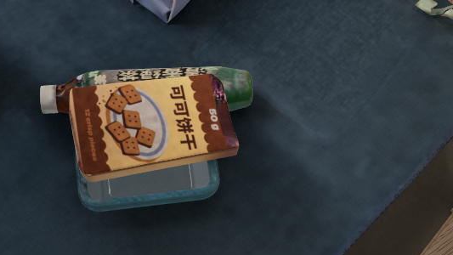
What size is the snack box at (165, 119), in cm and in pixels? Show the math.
Real span ≈ 15.9 cm
Endpoints: (73, 137), (228, 107)
Apparent span = √((228 - 73)² + (137 - 107)²) = 158 px
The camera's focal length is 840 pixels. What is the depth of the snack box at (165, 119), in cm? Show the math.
Depth = focal length × real span / apparent span = 840 × 15.9 / 158 = 84.5 cm
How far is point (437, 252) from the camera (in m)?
1.429
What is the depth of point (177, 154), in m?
0.825
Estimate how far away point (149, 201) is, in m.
0.834
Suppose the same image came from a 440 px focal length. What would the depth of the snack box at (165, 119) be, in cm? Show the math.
Depth = focal length × real span / apparent span = 440 × 15.9 / 158 = 44.3 cm
